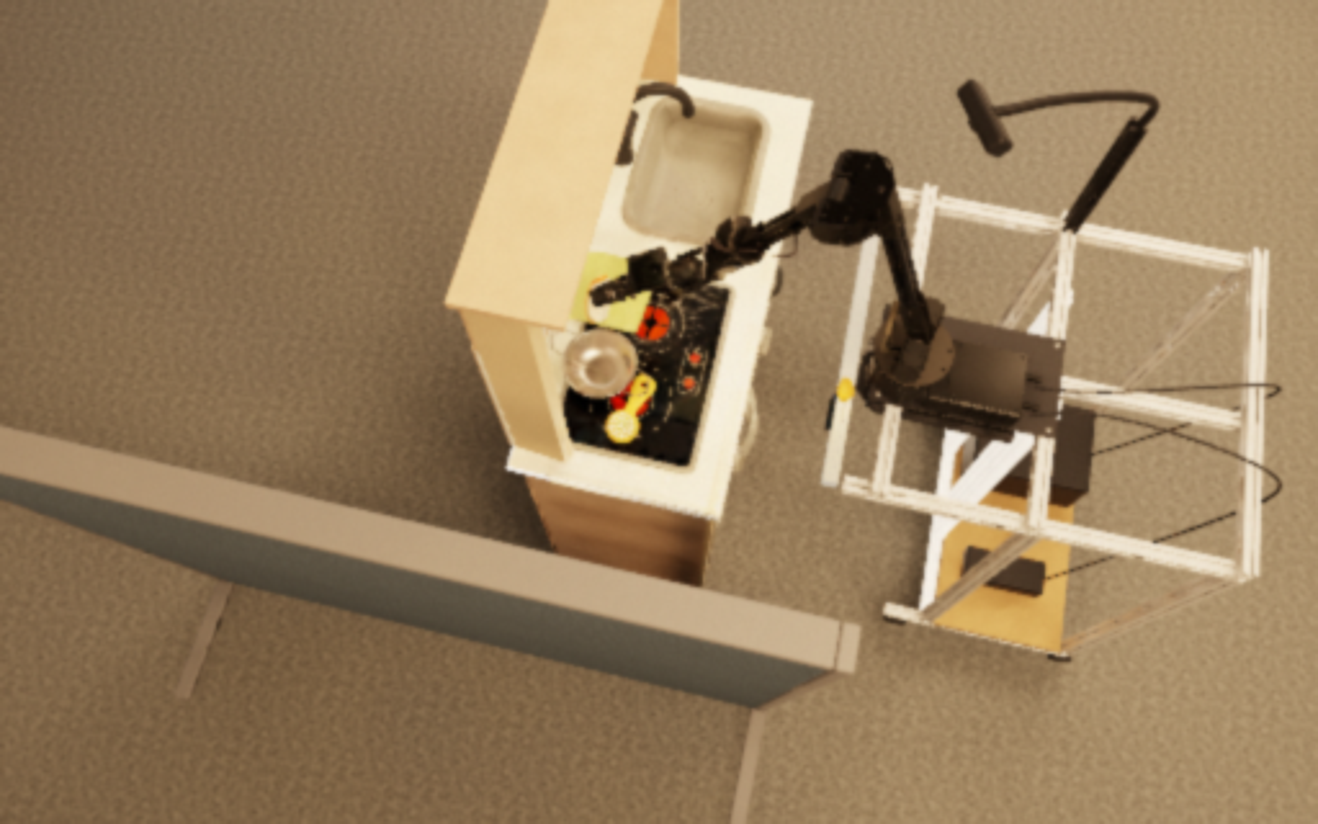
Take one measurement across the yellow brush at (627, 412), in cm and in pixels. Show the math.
Actual span ≈ 9.7 cm
Opposite edges: (616, 442), (642, 376)
Span in pixels = sqrt((642 - 616)^2 + (442 - 376)^2) = 71 px
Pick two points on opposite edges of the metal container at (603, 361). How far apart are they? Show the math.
Actual span ≈ 10.0 cm
Opposite edges: (561, 363), (637, 363)
Span in pixels = 637 - 561 = 76 px
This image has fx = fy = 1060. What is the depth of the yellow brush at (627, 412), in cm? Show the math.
Distance = focal length * actual span / span in pixels = 1060 * 9.7 / 71 = 144.8 cm
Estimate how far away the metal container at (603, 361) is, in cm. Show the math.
Distance = focal length * actual span / span in pixels = 1060 * 10.0 / 76 = 139.5 cm
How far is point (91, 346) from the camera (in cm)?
217.4
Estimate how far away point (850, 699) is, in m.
1.911
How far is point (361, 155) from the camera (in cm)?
234.2
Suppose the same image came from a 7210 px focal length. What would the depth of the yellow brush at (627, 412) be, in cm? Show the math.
Distance = focal length * actual span / span in pixels = 7210 * 9.7 / 71 = 985.0 cm
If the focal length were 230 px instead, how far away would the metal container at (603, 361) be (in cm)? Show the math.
Distance = focal length * actual span / span in pixels = 230 * 10.0 / 76 = 30.3 cm
